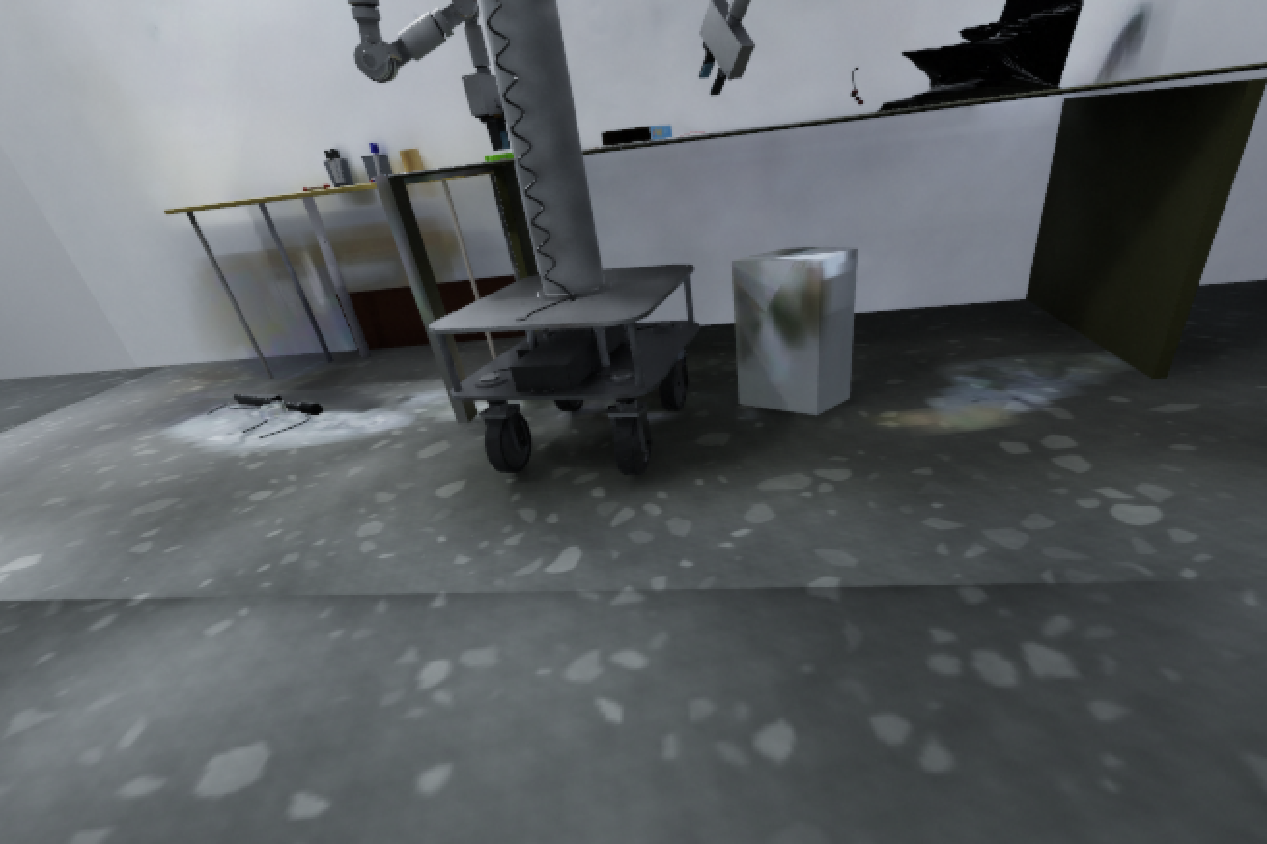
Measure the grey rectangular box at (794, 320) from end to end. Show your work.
Real size ≈ 45.0 cm
Endpoints: (794, 249), (794, 413)
Size in pixels = 413 - 249 = 164 px
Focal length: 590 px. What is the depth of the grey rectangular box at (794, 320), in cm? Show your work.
Distance from the camera = focal length · real size / size in pixels = 590 · 45.0 / 164 = 161.9 cm
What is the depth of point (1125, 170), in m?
1.79
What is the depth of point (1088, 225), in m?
2.00
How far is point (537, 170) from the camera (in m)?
1.32
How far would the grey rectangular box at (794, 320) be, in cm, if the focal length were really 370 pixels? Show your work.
Distance from the camera = focal length · real size / size in pixels = 370 · 45.0 / 164 = 101.5 cm
